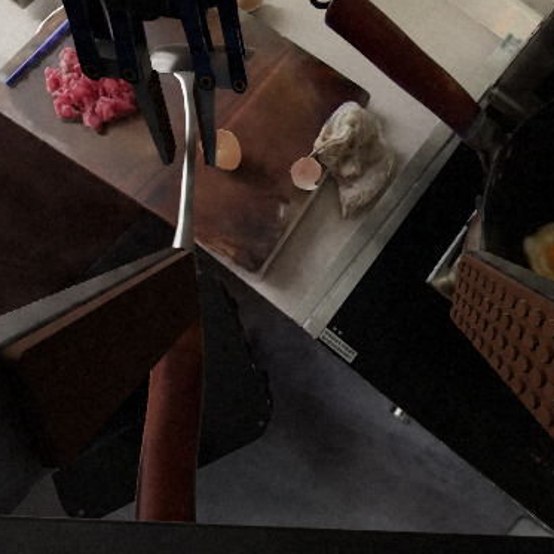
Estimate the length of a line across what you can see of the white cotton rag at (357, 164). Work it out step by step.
Actual size ≈ 12.4 cm
Endpoints: (330, 115), (375, 194)
Size in the image = √((375 − 330)² + (194 − 115)²) = 91 px
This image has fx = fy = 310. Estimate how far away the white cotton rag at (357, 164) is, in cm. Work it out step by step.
Depth = focal length × actual size / size in the image = 310 × 12.4 / 91 = 42.2 cm
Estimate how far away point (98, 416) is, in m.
0.052
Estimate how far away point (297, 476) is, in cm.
110.9
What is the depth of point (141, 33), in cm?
17.3
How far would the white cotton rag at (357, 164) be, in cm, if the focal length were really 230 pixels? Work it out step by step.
Depth = focal length × actual size / size in the image = 230 × 12.4 / 91 = 31.3 cm
